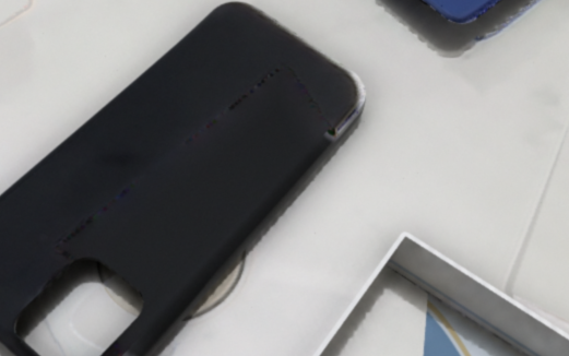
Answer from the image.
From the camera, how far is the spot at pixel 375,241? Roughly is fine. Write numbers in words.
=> twenty-four centimetres
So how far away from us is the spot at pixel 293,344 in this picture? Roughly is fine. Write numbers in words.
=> twenty-two centimetres
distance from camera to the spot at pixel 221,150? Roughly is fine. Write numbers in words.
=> twenty-four centimetres
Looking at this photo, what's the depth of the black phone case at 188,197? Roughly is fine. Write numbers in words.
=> twenty-three centimetres
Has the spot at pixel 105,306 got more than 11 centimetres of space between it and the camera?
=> yes
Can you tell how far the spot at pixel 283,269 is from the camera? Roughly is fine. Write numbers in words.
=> twenty-three centimetres
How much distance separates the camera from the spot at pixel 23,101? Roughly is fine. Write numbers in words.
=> twenty-six centimetres
